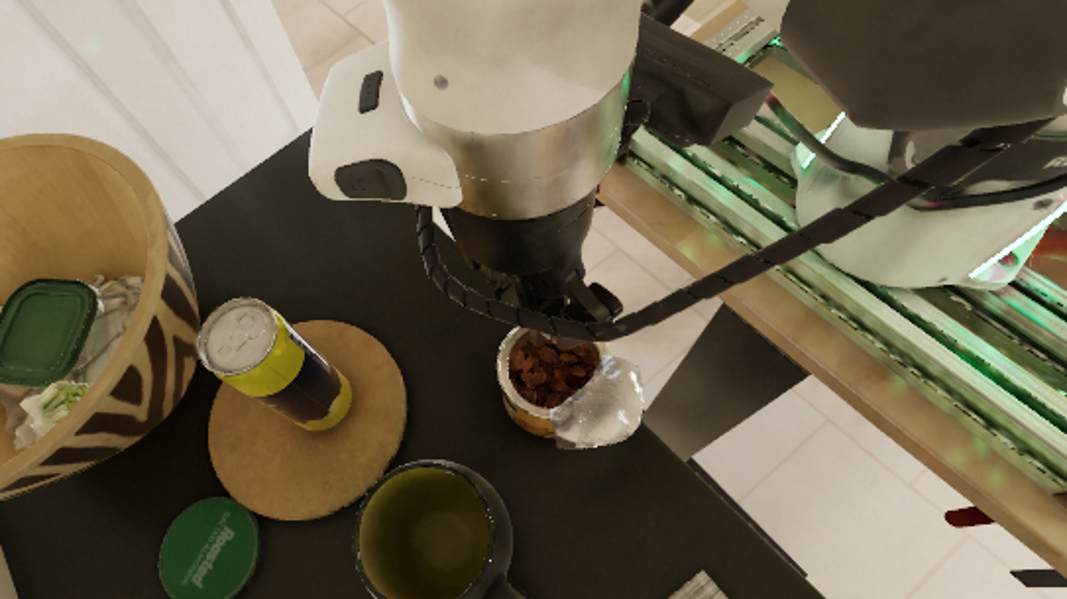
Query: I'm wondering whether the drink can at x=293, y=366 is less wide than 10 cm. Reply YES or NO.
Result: YES.
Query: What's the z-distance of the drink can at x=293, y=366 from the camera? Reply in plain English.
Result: Roughly 34.7 cm from the viewpoint.
